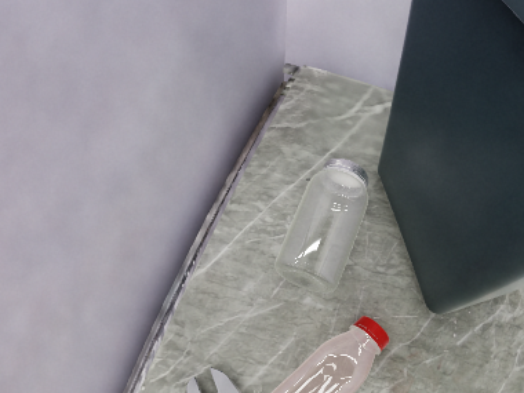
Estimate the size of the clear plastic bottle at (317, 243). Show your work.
True size ~ 13.7 cm
Endpoints: (301, 286), (348, 168)
Size in the image = sqrt((348 - 301)**2 + (286 - 168)**2) = 127 px
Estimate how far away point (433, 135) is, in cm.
30.0
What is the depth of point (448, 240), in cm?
31.9
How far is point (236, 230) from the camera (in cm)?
44.6
